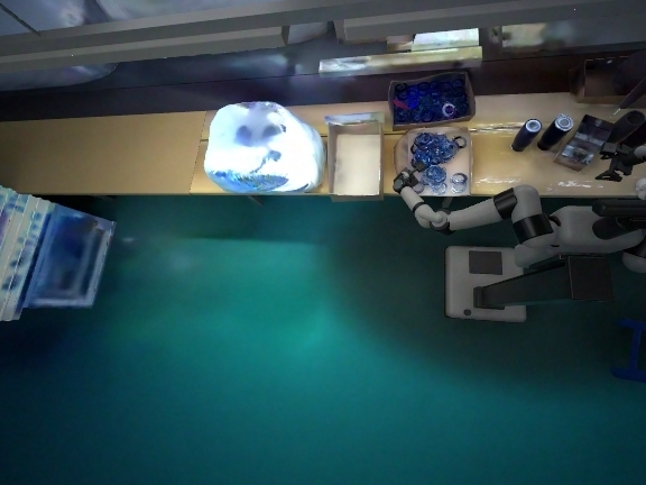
Query: In this picture, how far from the camera is the white plastic sack at pixel (256, 163), in feet? Just the number.
Result: 4.7
Query: From the camera's viewpoint, is the empty cardboard box at pixel (347, 166) closer in than the spot at (383, 384)? Yes or no?
Result: yes
Query: From the camera's point of view, is the spot at (264, 419) or the dark blue round case at pixel (525, 140) farther away?
Result: spot at (264, 419)
Query: How far from the dark blue round case at pixel (525, 140) is the white plastic sack at pixel (256, 163), in feet? Just the number.
Result: 4.2
Query: Looking at this photo, what's the depth of the spot at (612, 363), in feet? Just the number.
Result: 5.3
Query: What's the distance from my viewpoint to the spot at (137, 186), in feet? Just the number.
Result: 6.3
Query: Depth of the spot at (451, 326) from the viewer, in feet? Just the number.
Result: 6.3
